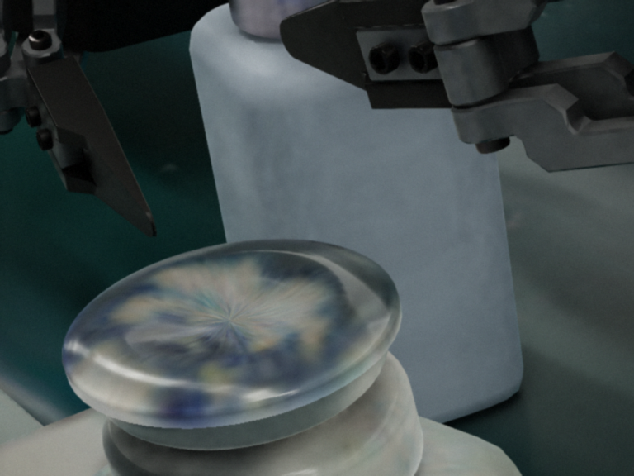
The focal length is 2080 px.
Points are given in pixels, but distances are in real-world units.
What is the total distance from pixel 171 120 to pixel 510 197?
12.8cm

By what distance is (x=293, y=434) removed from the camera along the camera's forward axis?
0.814 ft

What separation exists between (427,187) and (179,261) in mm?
167

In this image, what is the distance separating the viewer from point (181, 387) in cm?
24.4

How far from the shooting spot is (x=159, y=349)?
0.830ft

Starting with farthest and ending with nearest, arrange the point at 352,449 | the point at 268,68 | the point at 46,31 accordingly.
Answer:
the point at 46,31, the point at 268,68, the point at 352,449

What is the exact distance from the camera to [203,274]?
0.880ft

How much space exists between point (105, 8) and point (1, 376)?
0.101 m

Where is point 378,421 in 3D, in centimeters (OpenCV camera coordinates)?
(0.8, 2.2, 25.6)

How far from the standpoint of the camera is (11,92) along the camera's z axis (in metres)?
0.521

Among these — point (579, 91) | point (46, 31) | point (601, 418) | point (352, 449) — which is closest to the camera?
point (352, 449)

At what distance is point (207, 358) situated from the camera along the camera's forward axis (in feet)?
0.816

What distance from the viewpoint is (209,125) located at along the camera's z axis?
453 mm

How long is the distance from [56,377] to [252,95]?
0.120 metres

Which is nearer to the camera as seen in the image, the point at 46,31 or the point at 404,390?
the point at 404,390

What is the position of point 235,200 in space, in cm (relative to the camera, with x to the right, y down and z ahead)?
(-1.8, -0.8, 45.0)

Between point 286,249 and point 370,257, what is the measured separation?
16.6 centimetres

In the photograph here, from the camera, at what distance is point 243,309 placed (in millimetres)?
261

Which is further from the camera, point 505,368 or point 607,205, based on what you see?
point 607,205

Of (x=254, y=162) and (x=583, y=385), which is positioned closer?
(x=254, y=162)

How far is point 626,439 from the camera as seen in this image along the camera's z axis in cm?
44.6

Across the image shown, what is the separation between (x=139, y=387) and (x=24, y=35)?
328mm

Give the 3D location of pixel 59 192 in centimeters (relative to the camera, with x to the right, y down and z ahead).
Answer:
(-7.5, -1.3, 60.3)
